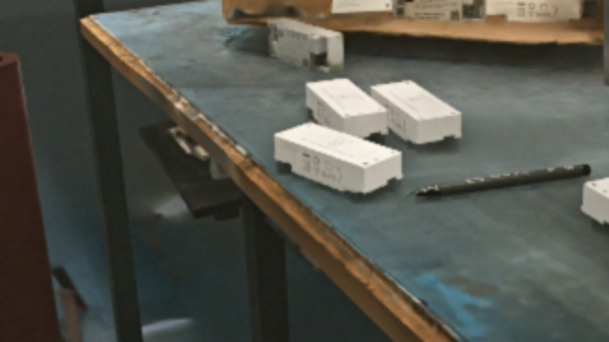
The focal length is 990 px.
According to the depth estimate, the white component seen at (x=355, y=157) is 68.1 cm from the camera.
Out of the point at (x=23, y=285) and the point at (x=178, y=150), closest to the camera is the point at (x=23, y=285).
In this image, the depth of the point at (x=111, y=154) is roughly 167.0 cm.
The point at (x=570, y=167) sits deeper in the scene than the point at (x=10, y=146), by 14.1 cm.
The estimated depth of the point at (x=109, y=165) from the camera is 167.5 cm.
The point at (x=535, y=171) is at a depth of 68.5 cm.
